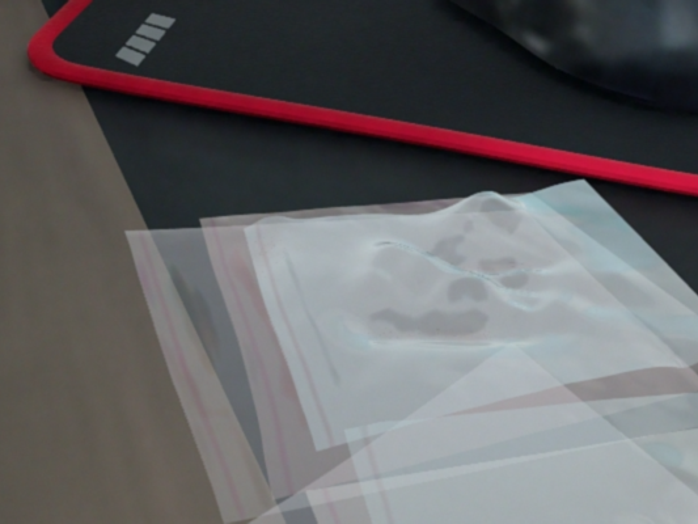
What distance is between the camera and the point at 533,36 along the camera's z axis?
1.195 feet

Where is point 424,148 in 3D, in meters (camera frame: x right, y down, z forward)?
(0.019, -0.028, 0.337)

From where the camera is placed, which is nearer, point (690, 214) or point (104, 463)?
point (104, 463)

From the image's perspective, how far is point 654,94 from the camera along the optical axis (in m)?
0.346

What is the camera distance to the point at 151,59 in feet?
1.183

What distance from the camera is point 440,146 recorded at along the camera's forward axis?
333 millimetres

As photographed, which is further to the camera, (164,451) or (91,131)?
(91,131)

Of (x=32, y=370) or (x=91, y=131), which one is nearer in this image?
(x=32, y=370)

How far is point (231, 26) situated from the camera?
0.380 m

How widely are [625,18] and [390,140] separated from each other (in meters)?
0.067

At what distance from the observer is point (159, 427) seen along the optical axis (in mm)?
249

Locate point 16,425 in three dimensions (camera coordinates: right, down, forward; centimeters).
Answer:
(-6.1, 3.0, 24.8)

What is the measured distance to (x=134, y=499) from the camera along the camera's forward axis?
0.234 metres

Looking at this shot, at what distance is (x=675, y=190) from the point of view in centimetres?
32.2

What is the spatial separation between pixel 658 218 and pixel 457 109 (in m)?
0.061

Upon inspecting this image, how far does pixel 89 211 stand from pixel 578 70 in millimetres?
134

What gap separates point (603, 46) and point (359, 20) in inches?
2.96
